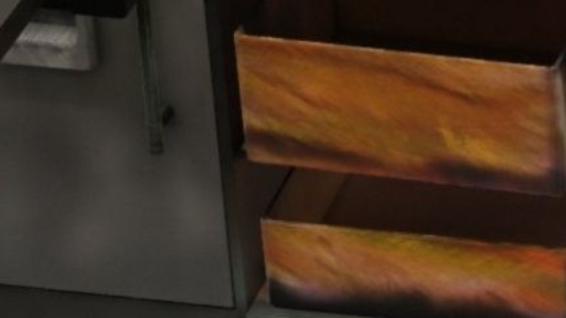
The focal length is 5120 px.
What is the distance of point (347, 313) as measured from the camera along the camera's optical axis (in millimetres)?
4562

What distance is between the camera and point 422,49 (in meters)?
4.639

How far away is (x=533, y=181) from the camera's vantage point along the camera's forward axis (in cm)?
440.5

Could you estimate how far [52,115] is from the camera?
4.545 m

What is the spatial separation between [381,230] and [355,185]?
0.284 feet

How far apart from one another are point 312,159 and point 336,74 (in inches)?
3.68

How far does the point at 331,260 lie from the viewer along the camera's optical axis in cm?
453.7

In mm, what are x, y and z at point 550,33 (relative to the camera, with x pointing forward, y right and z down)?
(4602, 241, -113)

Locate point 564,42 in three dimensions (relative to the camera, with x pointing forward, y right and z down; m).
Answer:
(4.602, 0.253, -0.105)

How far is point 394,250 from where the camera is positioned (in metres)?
4.510

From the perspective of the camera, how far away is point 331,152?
14.636 ft

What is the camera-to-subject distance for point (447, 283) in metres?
4.512

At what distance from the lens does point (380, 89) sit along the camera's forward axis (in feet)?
14.465

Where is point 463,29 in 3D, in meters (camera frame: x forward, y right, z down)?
(4.632, 0.163, -0.117)
